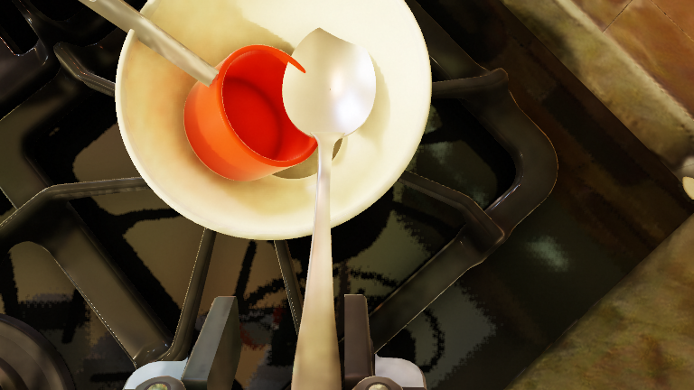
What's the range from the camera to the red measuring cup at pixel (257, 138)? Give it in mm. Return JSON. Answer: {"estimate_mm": 254}
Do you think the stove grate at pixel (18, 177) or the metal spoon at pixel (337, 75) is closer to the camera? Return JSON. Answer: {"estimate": "metal spoon"}
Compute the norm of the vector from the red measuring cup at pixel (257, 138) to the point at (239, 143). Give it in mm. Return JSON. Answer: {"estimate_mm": 44}
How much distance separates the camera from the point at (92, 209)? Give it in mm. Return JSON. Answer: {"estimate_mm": 318}
